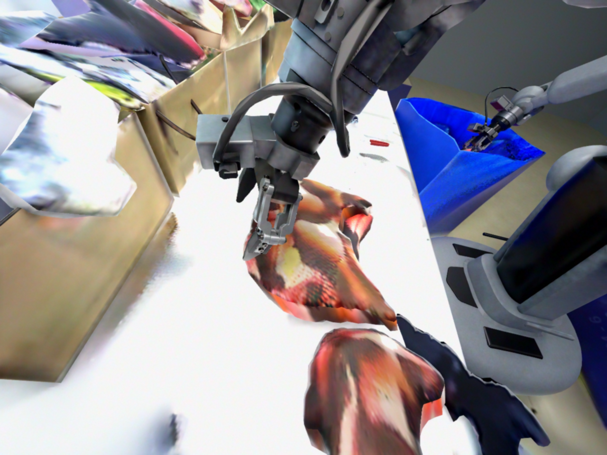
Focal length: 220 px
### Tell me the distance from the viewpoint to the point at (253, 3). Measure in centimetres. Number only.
66.5

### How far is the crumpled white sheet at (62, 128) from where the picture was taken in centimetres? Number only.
22.1

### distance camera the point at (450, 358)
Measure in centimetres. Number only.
33.3

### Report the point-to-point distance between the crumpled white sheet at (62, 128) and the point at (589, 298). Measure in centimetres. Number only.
105.7

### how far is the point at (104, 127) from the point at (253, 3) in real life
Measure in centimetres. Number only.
70.8

